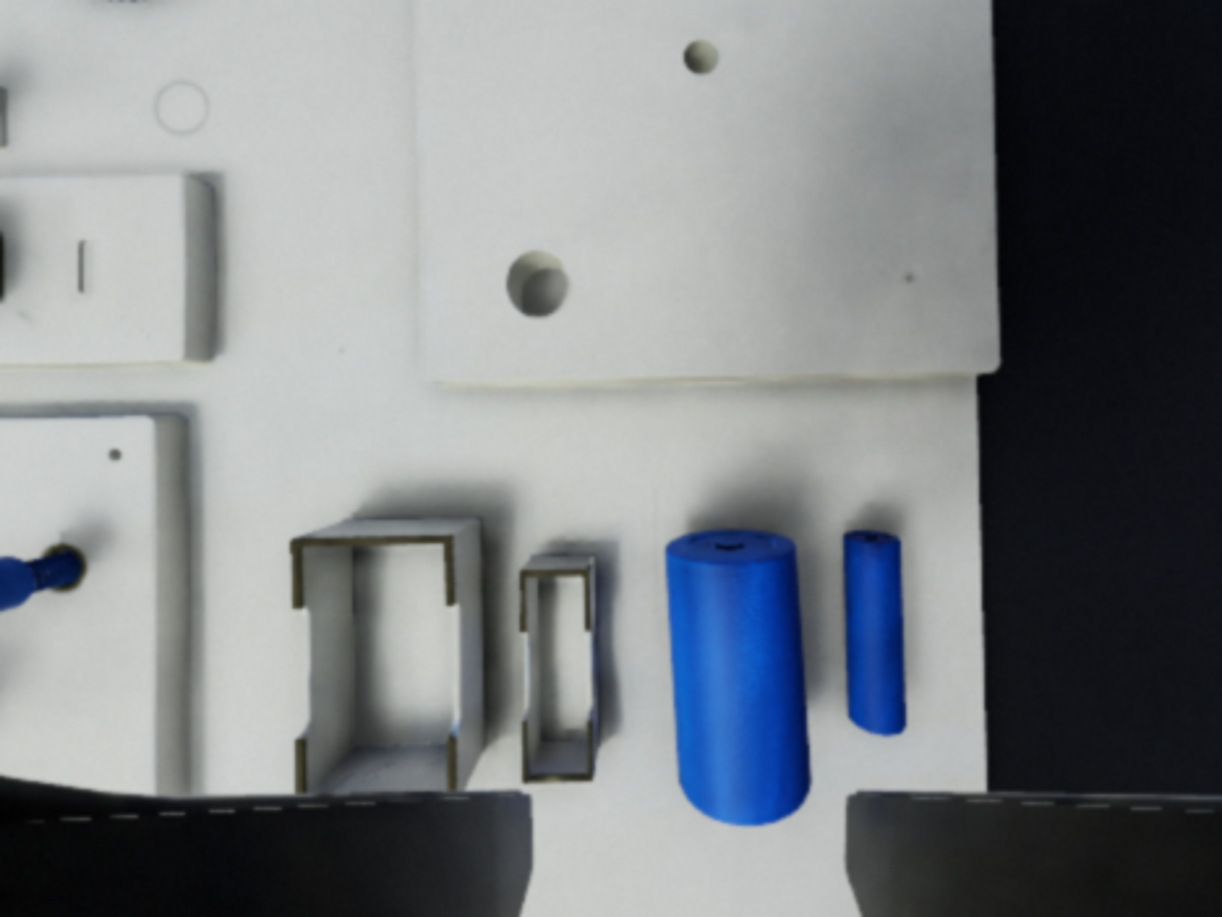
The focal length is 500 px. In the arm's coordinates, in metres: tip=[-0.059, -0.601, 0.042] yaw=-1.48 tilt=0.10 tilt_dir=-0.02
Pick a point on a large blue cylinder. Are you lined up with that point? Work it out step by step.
Large blue cylinder: pixel (737, 646)
Going straight down, the gripper lands at: (679, 663)
Gap right in the picture ≈ 0.013 m
Gap up in the picture ≈ 0.008 m
Picture right, in the arm's axes = (cos(yaw), sin(yaw)) = (cos(-1.48), sin(-1.48)) = (0.091, -0.996)
Picture up, in the arm's axes = (-sin(yaw), cos(yaw)) = (0.996, 0.091)
Move = gap right * picture right + gap up * picture up = 0.013 * (0.091, -0.996) + 0.008 * (0.996, 0.091) = (0.009, -0.012) m
Goal = tip + move = (-0.059, -0.601) + (0.009, -0.012) = (-0.050, -0.613) m
Length of the move = sqrt(0.009^2 + (-0.012)^2) = 0.015 m
Lined up (within 0.02 m)? 0.015 < 0.02, so yes
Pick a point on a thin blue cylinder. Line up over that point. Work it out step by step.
Thin blue cylinder: pixel (873, 711)
Going straight down, the gripper lands at: (679, 663)
Gap right in the picture ≈ 0.051 m
Gap up in the picture ≈ -0.018 m
Picture right, in the arm's axes = (cos(yaw), sin(yaw)) = (cos(-1.48), sin(-1.48)) = (0.091, -0.996)
Picture up, in the arm's axes = (-sin(yaw), cos(yaw)) = (0.996, 0.091)
Move = gap right * picture right + gap up * picture up = 0.051 * (0.091, -0.996) + (-0.018) * (0.996, 0.091) = (-0.013, -0.052) m
Goal = tip + move = (-0.059, -0.601) + (-0.013, -0.052) = (-0.072, -0.653) m
Length of the move = sqrt((-0.013)^2 + (-0.052)^2) = 0.054 m
Lined up already (within 0.02 m)? 0.054 >= 0.02, so no
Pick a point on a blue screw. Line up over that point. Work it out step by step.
Blue screw: pixel (3, 576)
Going straight down, the gripper lands at: (679, 663)
Gap right in the picture ≈ -0.156 m
Gap up in the picture ≈ 0.021 m
Picture right, in the arm's axes = (cos(yaw), sin(yaw)) = (cos(-1.48), sin(-1.48)) = (0.091, -0.996)
Picture up, in the arm's axes = (-sin(yaw), cos(yaw)) = (0.996, 0.091)
Move = gap right * picture right + gap up * picture up = -0.156 * (0.091, -0.996) + 0.021 * (0.996, 0.091) = (0.007, 0.157) m
Goal = tip + move = (-0.059, -0.601) + (0.007, 0.157) = (-0.052, -0.444) m
Length of the move = sqrt(0.007^2 + 0.157^2) = 0.157 m
Lined up already (within 0.02 m)? 0.157 >= 0.02, so no
